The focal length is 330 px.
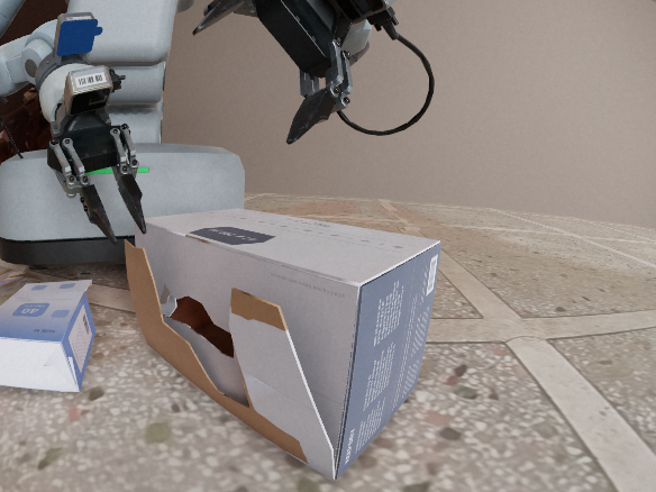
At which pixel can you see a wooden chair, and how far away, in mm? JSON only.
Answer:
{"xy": [1, 146], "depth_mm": 529}

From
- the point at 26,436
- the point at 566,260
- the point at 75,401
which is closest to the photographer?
the point at 26,436

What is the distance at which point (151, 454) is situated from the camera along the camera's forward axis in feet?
0.645

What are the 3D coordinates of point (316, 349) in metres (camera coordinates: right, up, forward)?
(-0.006, -0.062, 0.190)

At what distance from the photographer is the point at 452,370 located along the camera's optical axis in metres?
0.355

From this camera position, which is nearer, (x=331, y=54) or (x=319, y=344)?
(x=319, y=344)

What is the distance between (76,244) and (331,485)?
1.776 ft

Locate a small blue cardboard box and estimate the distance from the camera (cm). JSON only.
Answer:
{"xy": [58, 330], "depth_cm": 24.1}

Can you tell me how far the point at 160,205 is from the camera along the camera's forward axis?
1.711ft

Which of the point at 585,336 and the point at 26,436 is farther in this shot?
the point at 585,336

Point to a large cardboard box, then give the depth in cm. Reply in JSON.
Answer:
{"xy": [306, 340], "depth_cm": 19.3}

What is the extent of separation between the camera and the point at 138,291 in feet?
0.951

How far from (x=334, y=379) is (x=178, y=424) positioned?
0.162 m

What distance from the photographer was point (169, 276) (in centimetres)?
28.3

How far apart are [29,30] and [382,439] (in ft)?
6.306

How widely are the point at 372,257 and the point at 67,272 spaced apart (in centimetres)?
66.9

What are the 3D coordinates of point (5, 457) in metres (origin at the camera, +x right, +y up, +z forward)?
(-0.249, -0.176, 0.129)

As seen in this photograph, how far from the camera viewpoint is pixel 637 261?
94.2cm

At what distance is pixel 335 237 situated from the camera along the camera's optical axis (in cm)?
27.8

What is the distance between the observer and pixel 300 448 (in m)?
0.207
